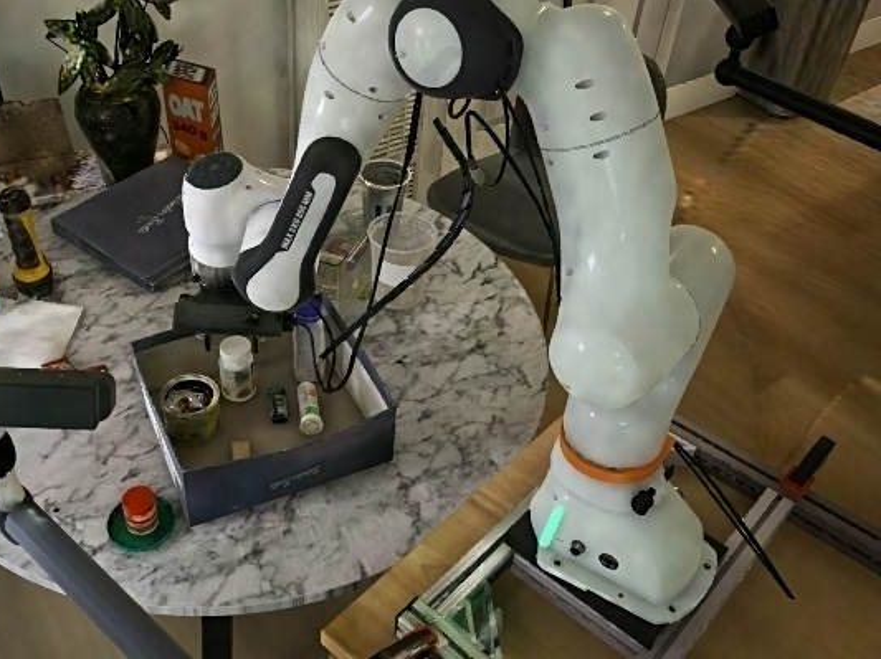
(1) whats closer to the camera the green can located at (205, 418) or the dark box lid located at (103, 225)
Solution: The green can, it seems.
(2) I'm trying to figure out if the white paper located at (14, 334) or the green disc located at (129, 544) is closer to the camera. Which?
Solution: The green disc, it seems.
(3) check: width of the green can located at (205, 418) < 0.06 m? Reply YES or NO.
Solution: NO
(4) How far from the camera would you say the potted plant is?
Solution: I'd estimate 1.89 m.
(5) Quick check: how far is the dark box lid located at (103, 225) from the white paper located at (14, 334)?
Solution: Straight line: 0.30 m.
